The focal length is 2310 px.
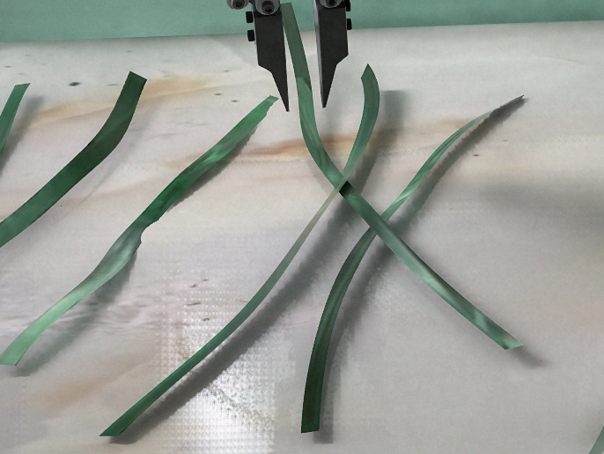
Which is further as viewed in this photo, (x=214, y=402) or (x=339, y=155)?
(x=339, y=155)

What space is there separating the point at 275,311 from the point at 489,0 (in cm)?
45.3

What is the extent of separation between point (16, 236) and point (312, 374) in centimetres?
22.7

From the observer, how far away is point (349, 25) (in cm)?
101.9

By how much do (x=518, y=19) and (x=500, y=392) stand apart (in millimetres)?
532

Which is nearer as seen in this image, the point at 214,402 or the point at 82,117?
the point at 214,402

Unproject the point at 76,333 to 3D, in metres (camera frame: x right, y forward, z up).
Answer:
(-0.089, 0.911, -0.042)

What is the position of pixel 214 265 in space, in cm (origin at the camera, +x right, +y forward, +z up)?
(-3.6, 96.3, -1.6)

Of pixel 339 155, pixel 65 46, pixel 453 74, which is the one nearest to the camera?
pixel 339 155

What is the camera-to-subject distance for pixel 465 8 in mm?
1322

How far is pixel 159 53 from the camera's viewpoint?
127.1 centimetres

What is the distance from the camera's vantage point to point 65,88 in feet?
4.027

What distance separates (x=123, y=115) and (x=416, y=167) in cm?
17.3

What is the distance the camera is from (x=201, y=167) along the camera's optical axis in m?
1.072

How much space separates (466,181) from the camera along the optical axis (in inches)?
40.38

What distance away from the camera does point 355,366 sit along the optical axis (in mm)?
852

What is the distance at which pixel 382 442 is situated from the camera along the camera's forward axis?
790 mm

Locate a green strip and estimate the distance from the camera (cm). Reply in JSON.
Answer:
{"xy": [505, 338], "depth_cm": 84.4}
